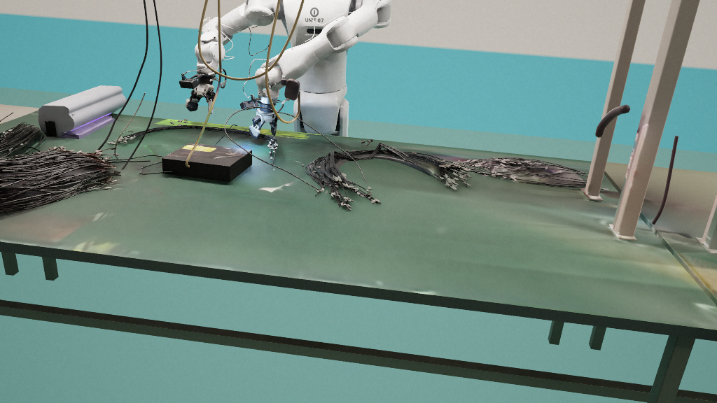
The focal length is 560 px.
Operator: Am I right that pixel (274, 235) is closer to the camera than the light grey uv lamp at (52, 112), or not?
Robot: yes
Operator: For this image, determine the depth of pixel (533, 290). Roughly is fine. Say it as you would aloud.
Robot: one hundred thirty-one centimetres
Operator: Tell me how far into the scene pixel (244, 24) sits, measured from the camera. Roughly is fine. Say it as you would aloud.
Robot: two hundred forty centimetres
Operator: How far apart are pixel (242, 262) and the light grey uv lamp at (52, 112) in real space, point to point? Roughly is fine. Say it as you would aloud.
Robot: one hundred thirty centimetres
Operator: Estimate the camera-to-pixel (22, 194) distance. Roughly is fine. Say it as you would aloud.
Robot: one hundred fifty-six centimetres
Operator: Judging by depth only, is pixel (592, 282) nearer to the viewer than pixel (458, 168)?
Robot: yes
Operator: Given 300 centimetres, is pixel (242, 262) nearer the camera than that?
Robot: yes
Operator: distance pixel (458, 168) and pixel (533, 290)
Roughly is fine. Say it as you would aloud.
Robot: seventy-nine centimetres
